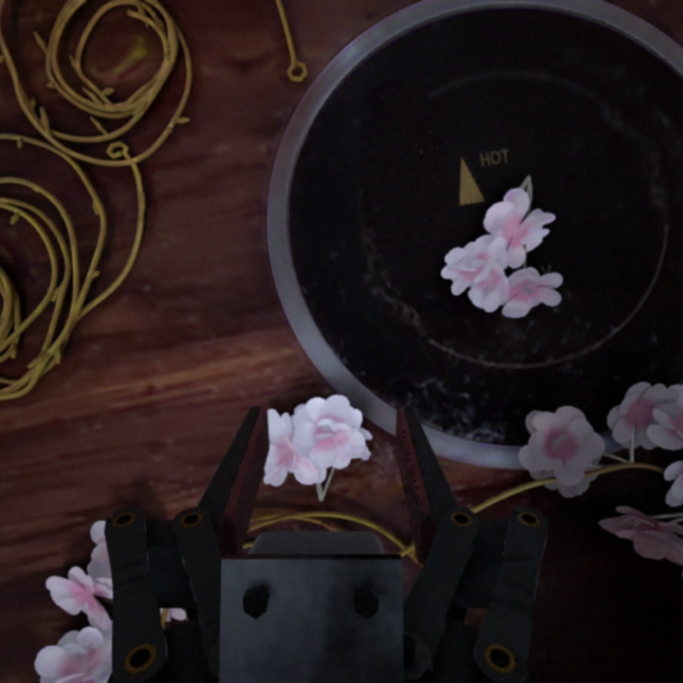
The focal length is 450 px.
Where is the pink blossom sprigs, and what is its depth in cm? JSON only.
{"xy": [300, 450], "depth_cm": 25.4}
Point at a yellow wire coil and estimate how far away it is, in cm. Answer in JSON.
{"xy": [138, 101], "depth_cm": 28.7}
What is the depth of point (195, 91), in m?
0.299
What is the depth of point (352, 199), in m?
0.290
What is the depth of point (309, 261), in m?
0.288
